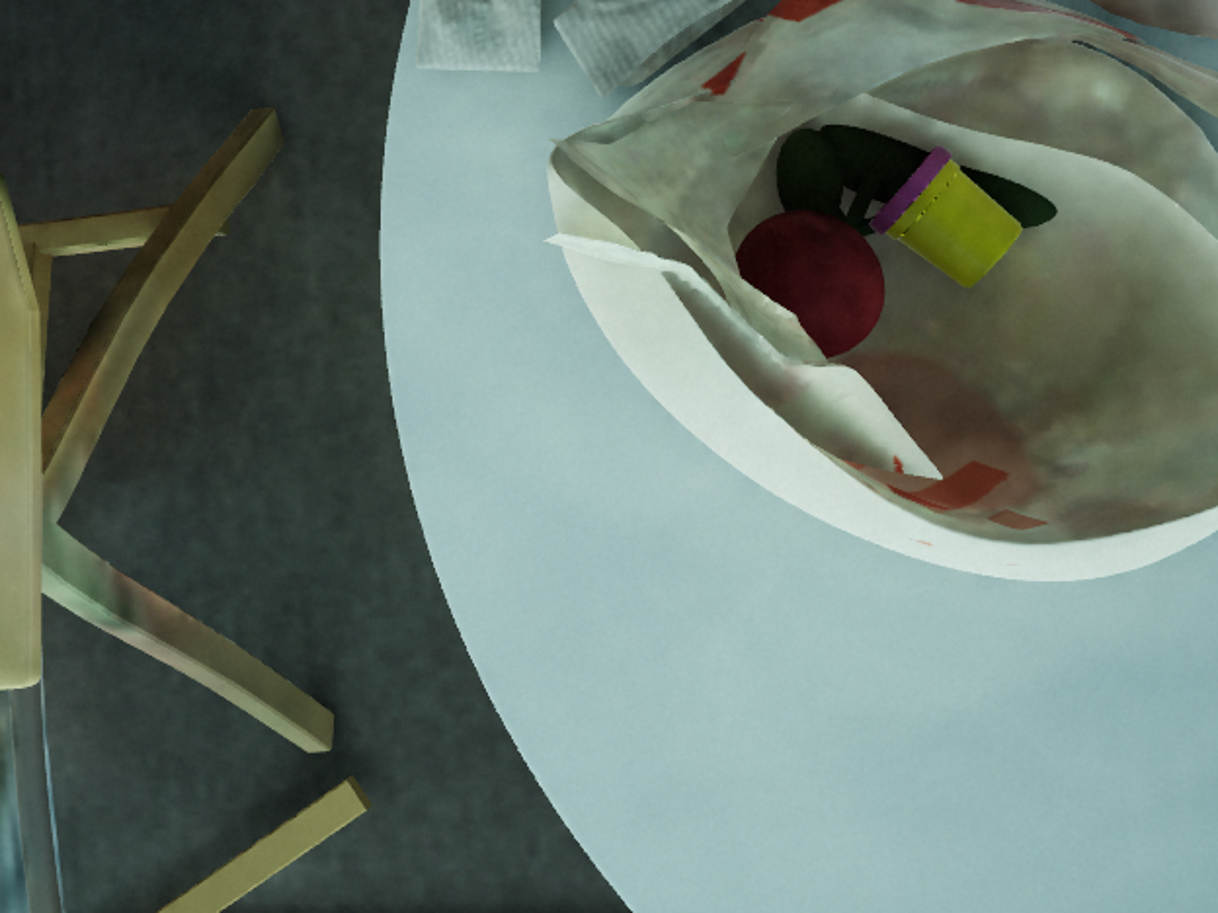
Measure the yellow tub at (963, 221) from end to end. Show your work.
True span ≈ 5.6 cm
Opposite edges: (903, 183), (995, 263)
Span in the image = √((995 - 903)² + (263 - 183)²) = 122 px
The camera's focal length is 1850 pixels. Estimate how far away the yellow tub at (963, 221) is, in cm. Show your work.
Distance from the camera = focal length × true span / span in the image = 1850 × 5.6 / 122 = 84.9 cm
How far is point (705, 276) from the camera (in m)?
0.93
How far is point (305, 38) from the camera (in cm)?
181.9
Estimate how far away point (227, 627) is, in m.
1.82
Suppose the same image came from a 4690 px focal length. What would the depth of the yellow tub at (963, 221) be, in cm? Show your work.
Distance from the camera = focal length × true span / span in the image = 4690 × 5.6 / 122 = 215.3 cm
